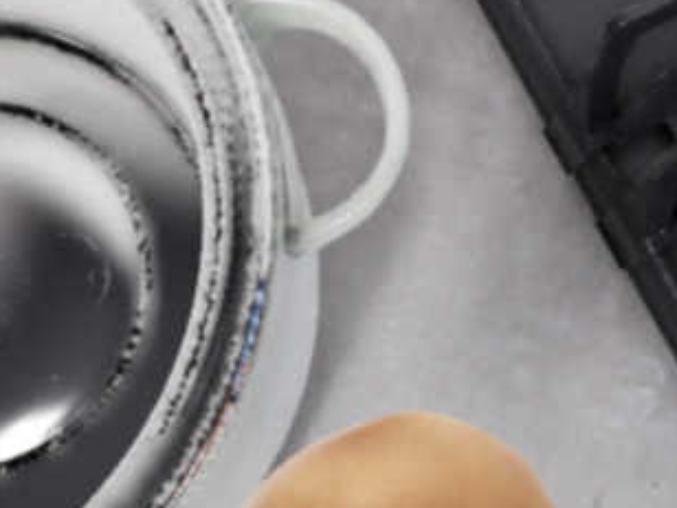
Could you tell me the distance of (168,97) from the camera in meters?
0.28

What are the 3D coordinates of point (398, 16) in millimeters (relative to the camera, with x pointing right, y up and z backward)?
(26, 101, -339)

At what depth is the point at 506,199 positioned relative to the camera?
0.32 m

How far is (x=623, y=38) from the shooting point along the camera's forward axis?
10.39 inches

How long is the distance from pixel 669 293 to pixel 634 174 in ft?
0.17

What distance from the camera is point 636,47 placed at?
32.7cm

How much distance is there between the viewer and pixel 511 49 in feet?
1.08

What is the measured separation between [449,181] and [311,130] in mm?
61

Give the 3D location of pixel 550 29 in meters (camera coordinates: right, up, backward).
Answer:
(0.088, 0.093, -0.330)

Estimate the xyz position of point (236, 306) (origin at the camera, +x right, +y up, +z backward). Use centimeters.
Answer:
(-2.4, -1.3, -18.4)

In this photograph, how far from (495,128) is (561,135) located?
0.090 ft

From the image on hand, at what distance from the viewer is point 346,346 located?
30.9 centimetres

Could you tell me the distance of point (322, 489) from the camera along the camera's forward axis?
9.7 cm

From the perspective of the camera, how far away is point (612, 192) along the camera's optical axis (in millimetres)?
302

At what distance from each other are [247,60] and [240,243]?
0.04m

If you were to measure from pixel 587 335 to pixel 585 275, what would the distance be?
0.078ft

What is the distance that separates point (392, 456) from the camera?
101mm
